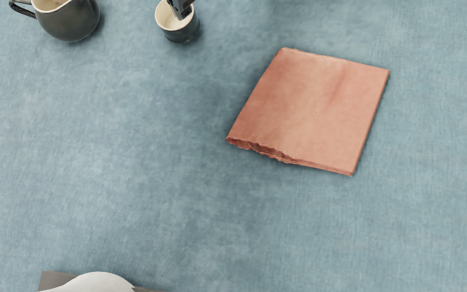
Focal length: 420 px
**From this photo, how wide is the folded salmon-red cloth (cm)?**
around 15.9 centimeters

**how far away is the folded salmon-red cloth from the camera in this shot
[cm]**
around 54.3 centimeters

